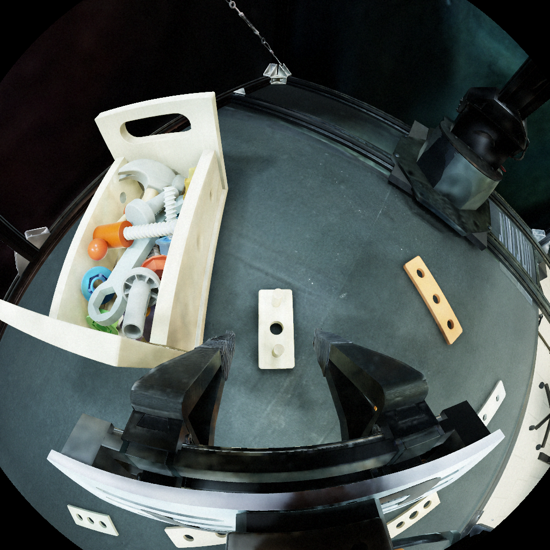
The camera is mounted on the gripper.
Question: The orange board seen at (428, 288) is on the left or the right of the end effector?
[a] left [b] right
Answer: b

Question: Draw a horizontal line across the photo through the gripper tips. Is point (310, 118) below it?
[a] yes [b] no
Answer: b

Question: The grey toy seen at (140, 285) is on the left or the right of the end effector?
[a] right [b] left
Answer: b

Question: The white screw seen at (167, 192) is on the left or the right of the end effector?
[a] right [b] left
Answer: b

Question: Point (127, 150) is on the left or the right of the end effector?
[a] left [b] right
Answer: a

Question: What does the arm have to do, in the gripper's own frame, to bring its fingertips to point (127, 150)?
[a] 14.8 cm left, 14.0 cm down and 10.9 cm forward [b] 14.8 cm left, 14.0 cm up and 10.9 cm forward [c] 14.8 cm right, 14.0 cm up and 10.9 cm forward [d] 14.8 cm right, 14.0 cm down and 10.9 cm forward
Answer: b

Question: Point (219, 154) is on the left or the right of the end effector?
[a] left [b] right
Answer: a

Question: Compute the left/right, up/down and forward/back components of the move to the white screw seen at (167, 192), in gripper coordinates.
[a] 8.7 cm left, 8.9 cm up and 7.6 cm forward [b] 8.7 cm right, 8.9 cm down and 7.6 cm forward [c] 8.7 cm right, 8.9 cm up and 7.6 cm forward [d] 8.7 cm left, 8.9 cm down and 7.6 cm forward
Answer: a

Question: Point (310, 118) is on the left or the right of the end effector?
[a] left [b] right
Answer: b

